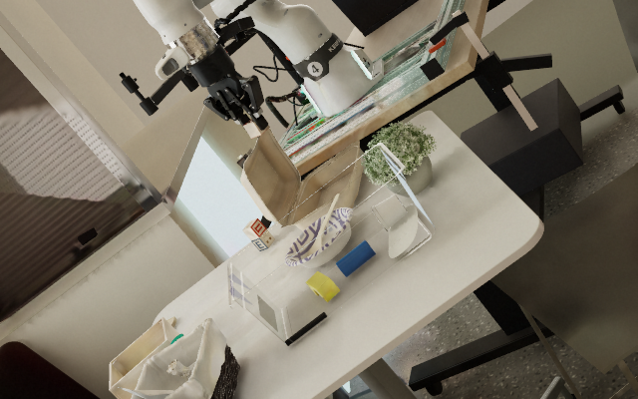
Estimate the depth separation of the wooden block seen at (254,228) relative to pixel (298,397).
0.58 metres
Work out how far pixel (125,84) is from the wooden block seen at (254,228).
0.60 metres
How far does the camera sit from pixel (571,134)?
2.58 metres
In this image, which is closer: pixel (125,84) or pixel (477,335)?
Pixel (125,84)
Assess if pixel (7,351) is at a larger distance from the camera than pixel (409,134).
Yes
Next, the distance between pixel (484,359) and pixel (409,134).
0.92 metres
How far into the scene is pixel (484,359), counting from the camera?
2.08 metres
